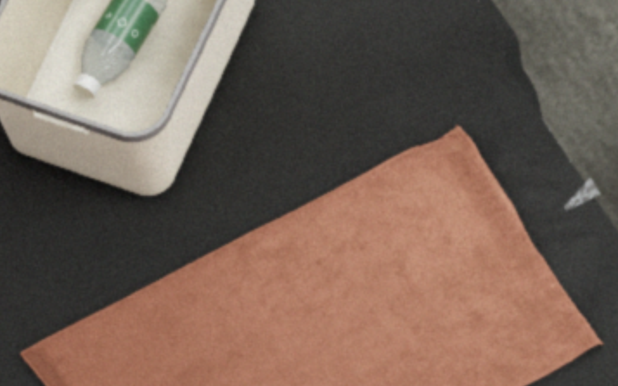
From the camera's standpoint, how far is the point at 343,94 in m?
4.849

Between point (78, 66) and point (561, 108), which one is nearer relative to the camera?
point (78, 66)

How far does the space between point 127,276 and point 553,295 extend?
1.690 ft

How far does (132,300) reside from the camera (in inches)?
186.86

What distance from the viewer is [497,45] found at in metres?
4.863

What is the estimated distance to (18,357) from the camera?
473.0cm

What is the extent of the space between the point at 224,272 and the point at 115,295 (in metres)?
0.134

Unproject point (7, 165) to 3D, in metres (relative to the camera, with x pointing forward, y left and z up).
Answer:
(4.839, 0.369, 0.034)

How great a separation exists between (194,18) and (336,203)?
0.313 m

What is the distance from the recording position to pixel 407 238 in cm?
476.0

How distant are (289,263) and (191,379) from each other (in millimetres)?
189

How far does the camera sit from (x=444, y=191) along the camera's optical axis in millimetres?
4783

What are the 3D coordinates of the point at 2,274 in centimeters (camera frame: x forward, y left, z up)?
(477.8, 37.1, -9.9)

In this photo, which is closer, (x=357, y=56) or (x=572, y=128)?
(x=357, y=56)

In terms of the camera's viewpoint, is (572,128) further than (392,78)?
Yes

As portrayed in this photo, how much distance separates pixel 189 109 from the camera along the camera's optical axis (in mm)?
4746

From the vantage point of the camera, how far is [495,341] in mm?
4695
